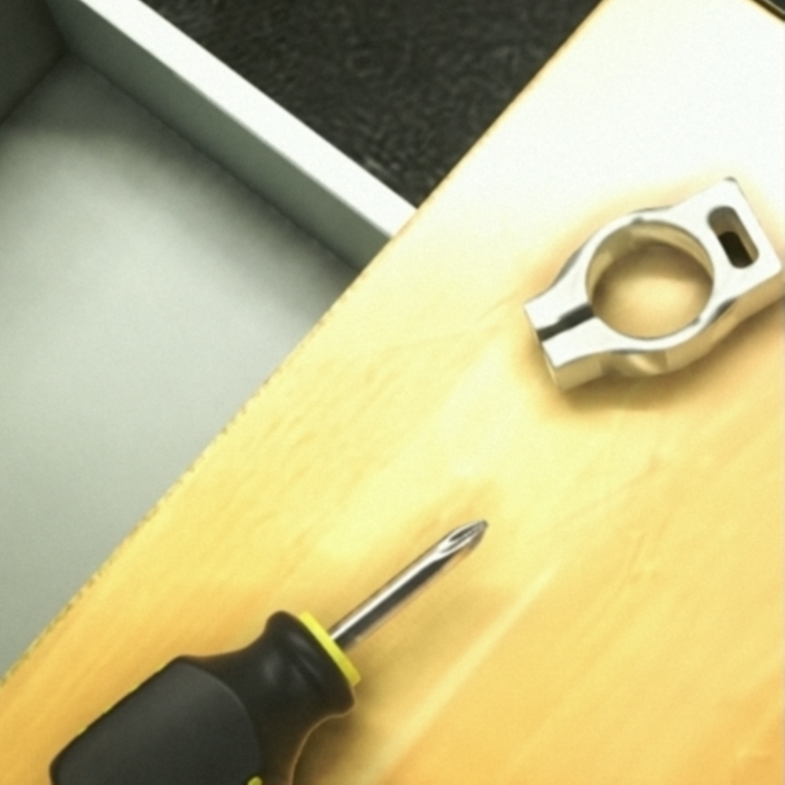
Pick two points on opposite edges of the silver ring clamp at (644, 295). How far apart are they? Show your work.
True size ≈ 5.1 cm
Edge pixels: (539, 348), (765, 235)
Size in the image = √((765 − 539)² + (348 − 235)²) = 253 px
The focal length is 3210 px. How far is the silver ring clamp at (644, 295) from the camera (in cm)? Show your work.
Depth = focal length × true size / size in the image = 3210 × 5.1 / 253 = 64.7 cm
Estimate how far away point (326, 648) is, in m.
0.620
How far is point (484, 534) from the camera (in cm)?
64.8
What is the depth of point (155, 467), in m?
0.887
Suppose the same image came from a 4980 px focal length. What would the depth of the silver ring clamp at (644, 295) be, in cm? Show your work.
Depth = focal length × true size / size in the image = 4980 × 5.1 / 253 = 100.4 cm
